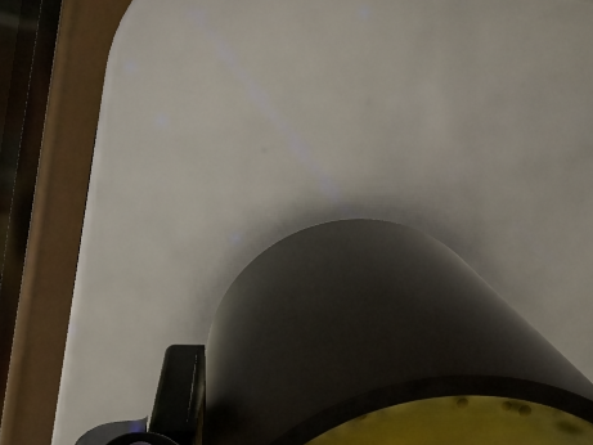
sensor-to-point at (427, 331) distance:
0.132 meters
spatial distance the point at (546, 184) to the point at (525, 30):
0.046 meters
the point at (219, 192) depth value:
0.229 meters
the point at (546, 184) distance from viewpoint:
0.235 meters
the point at (416, 245) distance from lens:
0.189 meters
depth at the point at (525, 30):
0.224 meters
